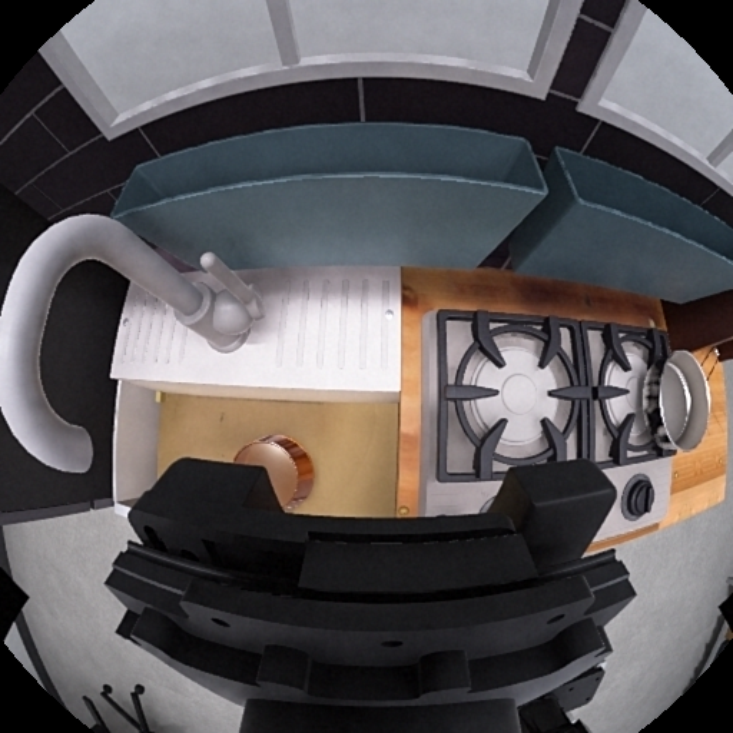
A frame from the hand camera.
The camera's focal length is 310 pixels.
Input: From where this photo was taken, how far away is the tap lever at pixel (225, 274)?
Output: about 7.2 in
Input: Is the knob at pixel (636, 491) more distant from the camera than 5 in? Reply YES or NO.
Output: YES
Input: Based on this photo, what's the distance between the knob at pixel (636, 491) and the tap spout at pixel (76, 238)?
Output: about 18.2 in
